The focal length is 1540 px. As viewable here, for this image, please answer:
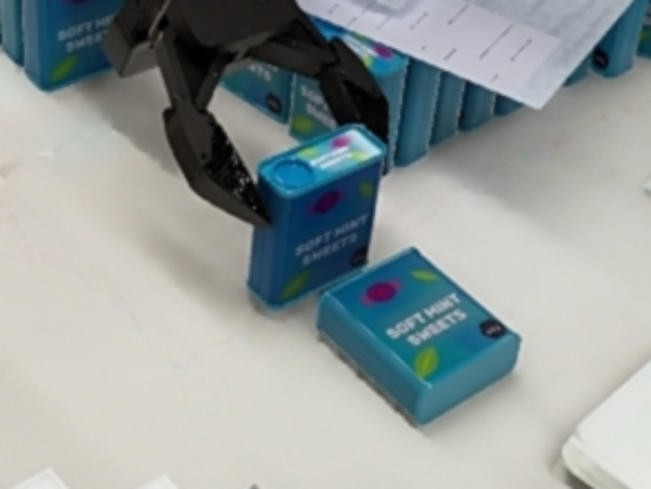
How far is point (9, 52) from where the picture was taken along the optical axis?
3.874ft

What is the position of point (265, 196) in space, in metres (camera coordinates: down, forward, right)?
(-0.029, 0.946, -0.037)

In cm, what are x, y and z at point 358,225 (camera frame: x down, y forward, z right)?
(-1.2, 99.7, 2.2)

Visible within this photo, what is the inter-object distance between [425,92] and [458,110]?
63mm

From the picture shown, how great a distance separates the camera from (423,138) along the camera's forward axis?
1.124 m

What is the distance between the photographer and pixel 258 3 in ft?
3.211

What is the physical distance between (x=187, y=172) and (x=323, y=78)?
121mm

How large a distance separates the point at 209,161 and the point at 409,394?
7.31 inches

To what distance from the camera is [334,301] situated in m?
0.969

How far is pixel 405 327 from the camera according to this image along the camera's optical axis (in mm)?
956

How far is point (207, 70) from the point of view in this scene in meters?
0.972

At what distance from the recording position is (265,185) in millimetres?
941

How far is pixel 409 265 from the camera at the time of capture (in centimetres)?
99.8

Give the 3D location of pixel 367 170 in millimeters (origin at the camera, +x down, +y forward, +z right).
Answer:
(-47, 966, 26)

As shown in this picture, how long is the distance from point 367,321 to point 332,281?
0.215ft

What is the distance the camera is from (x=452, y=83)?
111.7 cm
